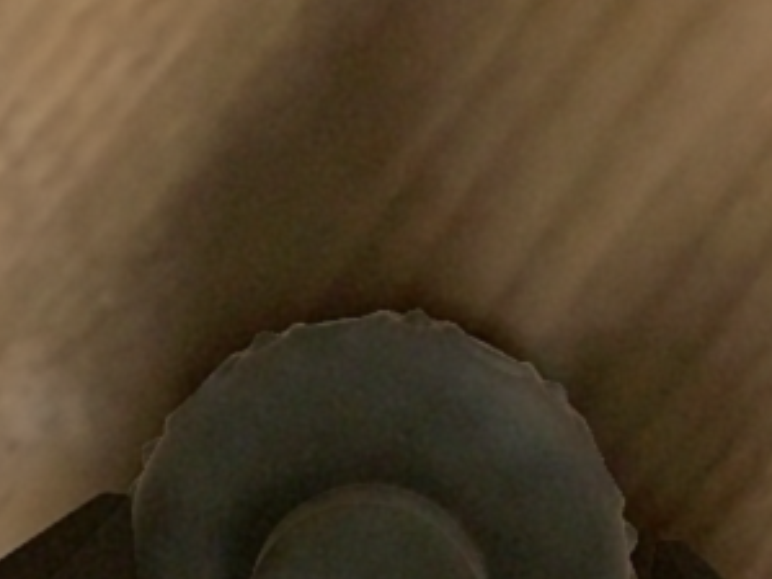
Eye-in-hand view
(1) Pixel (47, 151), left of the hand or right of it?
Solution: left
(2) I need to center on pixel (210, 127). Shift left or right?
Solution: left
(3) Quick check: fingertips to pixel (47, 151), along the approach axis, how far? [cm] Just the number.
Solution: 3.9
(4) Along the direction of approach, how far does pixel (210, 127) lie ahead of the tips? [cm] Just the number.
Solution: 4.1
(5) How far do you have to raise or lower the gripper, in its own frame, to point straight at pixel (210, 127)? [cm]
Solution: 3.3 up
